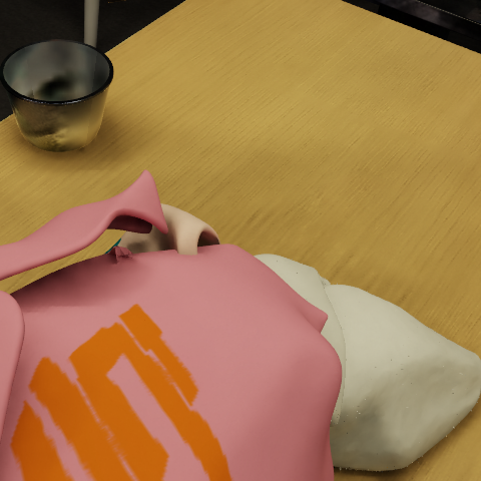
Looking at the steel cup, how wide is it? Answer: approx. 75mm
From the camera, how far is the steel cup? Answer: approx. 635mm
